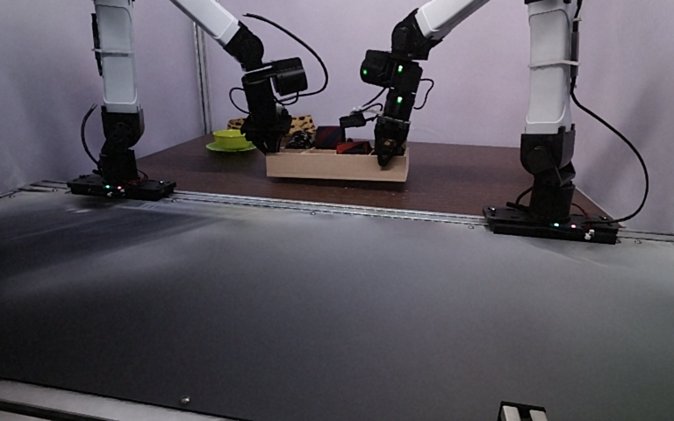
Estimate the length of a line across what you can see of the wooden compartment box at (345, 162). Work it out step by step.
Actual size ~ 31.4 cm
Edge pixels: (265, 161), (408, 164)
Size in the image = sqrt((408 - 265)**2 + (164 - 161)**2) = 143 px
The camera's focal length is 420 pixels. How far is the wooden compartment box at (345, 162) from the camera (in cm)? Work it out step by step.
Distance = focal length * actual size / size in the image = 420 * 31.4 / 143 = 92.2 cm
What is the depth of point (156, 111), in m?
1.303
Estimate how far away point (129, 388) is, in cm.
35.0
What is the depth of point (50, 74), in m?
0.911
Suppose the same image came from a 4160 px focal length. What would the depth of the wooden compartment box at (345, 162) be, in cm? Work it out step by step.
Distance = focal length * actual size / size in the image = 4160 * 31.4 / 143 = 913.5 cm
